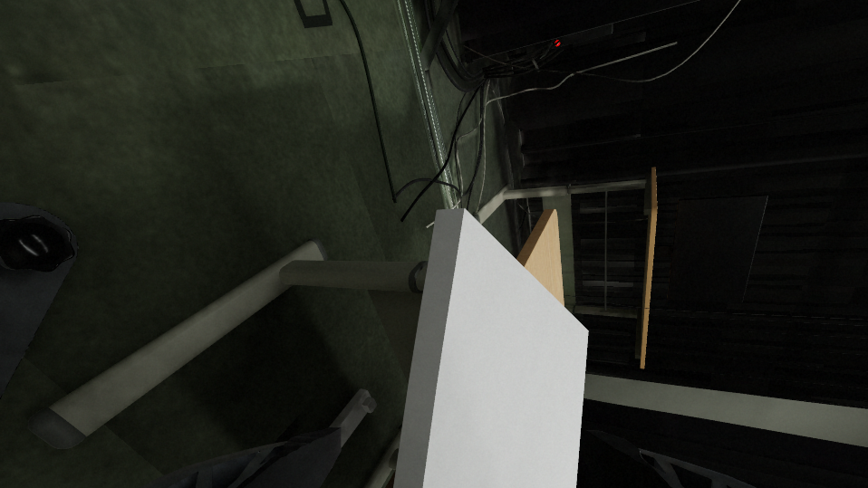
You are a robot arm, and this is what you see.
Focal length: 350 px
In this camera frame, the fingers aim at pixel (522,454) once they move down.
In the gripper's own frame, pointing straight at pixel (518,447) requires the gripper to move down.
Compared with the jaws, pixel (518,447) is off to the right.
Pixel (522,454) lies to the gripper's right.
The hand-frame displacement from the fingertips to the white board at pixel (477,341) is 0.9 cm to the right, 0.2 cm up and 16.9 cm forward.
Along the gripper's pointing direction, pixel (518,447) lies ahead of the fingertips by 28.3 cm.
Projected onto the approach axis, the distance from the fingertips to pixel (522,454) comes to 29.7 cm.
